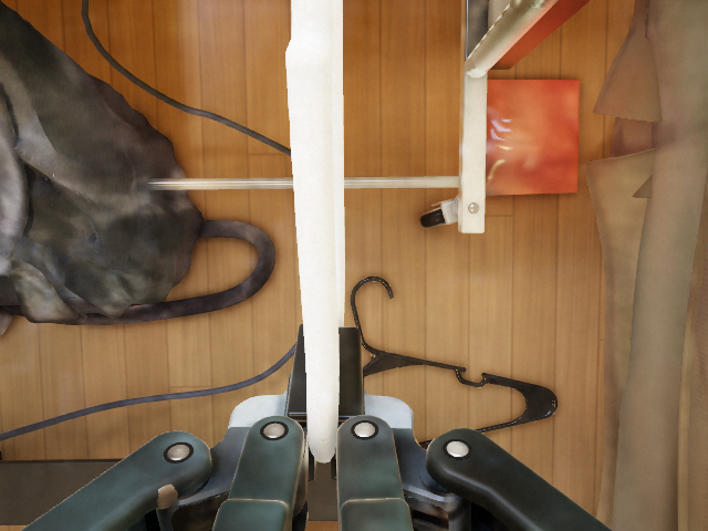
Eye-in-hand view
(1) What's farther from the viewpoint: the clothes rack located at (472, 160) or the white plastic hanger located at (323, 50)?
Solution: The clothes rack.
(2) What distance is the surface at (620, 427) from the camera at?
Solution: 80.3 cm.
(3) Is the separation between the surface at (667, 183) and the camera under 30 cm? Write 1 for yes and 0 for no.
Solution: 0
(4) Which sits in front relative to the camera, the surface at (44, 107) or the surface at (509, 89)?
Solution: The surface at (44, 107).
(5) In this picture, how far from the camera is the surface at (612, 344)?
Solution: 82.2 cm.
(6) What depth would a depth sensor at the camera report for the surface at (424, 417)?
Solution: 87.8 cm.
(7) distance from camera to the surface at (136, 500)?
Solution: 11.9 cm.
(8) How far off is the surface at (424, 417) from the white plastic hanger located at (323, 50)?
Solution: 82.4 cm.
